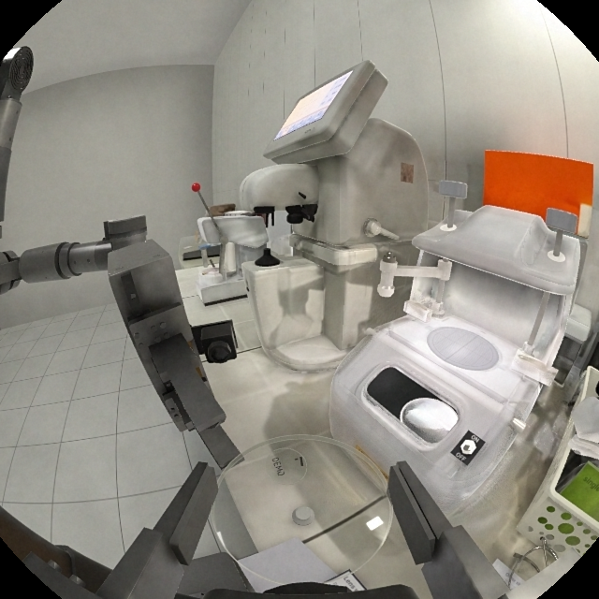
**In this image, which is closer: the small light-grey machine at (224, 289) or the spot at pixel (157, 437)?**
The small light-grey machine at (224, 289).

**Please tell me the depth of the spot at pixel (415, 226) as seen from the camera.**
0.367 m.

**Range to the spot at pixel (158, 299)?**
0.155 m.

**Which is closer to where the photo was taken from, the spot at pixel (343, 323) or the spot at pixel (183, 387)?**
The spot at pixel (183, 387).

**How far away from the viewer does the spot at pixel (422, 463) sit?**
0.143 m.

